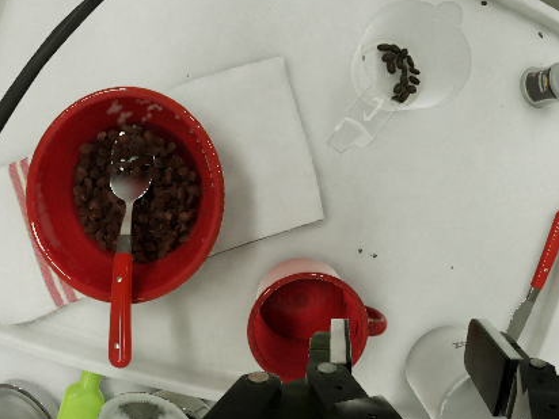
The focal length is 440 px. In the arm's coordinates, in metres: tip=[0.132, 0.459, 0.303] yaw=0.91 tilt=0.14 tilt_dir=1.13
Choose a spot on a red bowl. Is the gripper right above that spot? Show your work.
Red bowl: at (84, 125)
Going straight down, the gripper lands at: (329, 239)
Offset right in the image ≈ -0.203 m
Offset up in the image ≈ 0.101 m
Image right, in the arm's axes = (cos(yaw), sin(yaw)) = (cos(0.91), sin(0.91)) = (0.614, 0.790)
Image up, in the arm's axes = (-sin(yaw), cos(yaw)) = (-0.790, 0.614)
Move = offset right × image right + offset up × image up = -0.203 × (0.614, 0.790) + 0.101 × (-0.790, 0.614) = (-0.204, -0.098) m
Goal = tip + move = (0.132, 0.459) + (-0.204, -0.098) = (-0.072, 0.361) m
Distance to move = √((-0.204)² + (-0.098)²) = 0.226 m
Lined up (within 0.02 m)? 0.226 ≥ 0.02, so no
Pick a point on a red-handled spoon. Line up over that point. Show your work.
Red-handled spoon: at (121, 277)
Going straight down, the gripper lands at: (329, 239)
Offset right in the image ≈ -0.166 m
Offset up in the image ≈ -0.015 m
Image right, in the arm's axes = (cos(yaw), sin(yaw)) = (cos(0.91), sin(0.91)) = (0.614, 0.790)
Image up, in the arm's axes = (-sin(yaw), cos(yaw)) = (-0.790, 0.614)
Move = offset right × image right + offset up × image up = -0.166 × (0.614, 0.790) + (-0.015) × (-0.790, 0.614) = (-0.090, -0.140) m
Goal = tip + move = (0.132, 0.459) + (-0.090, -0.140) = (0.042, 0.319) m
Distance to move = √((-0.090)² + (-0.140)²) = 0.166 m
Already lined up (within 0.02 m)? 0.166 ≥ 0.02, so no
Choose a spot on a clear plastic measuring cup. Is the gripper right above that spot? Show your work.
Clear plastic measuring cup: at (447, 60)
Going straight down, the gripper lands at: (329, 239)
Offset right in the image ≈ 0.082 m
Offset up in the image ≈ 0.155 m
Image right, in the arm's axes = (cos(yaw), sin(yaw)) = (cos(0.91), sin(0.91)) = (0.614, 0.790)
Image up, in the arm's axes = (-sin(yaw), cos(yaw)) = (-0.790, 0.614)
Move = offset right × image right + offset up × image up = 0.082 × (0.614, 0.790) + 0.155 × (-0.790, 0.614) = (-0.072, 0.160) m
Goal = tip + move = (0.132, 0.459) + (-0.072, 0.160) = (0.060, 0.619) m
Distance to move = √((-0.072)² + 0.160²) = 0.175 m
Lined up (within 0.02 m)? 0.175 ≥ 0.02, so no
